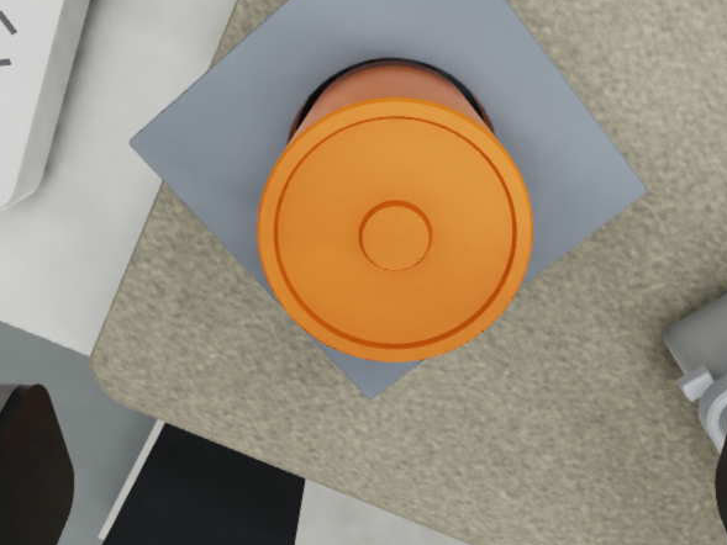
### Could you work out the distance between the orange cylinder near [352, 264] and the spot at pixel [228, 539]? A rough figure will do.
~56 centimetres

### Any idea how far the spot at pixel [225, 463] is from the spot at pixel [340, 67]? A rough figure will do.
~60 centimetres

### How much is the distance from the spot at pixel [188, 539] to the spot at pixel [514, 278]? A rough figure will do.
~55 centimetres

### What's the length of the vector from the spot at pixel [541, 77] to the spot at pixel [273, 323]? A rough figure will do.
~15 centimetres

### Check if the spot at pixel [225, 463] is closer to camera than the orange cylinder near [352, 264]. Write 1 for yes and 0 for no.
0

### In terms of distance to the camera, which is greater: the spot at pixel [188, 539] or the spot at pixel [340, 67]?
the spot at pixel [188, 539]

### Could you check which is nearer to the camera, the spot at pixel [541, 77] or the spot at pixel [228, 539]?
the spot at pixel [541, 77]

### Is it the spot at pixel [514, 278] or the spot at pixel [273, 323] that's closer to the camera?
the spot at pixel [514, 278]

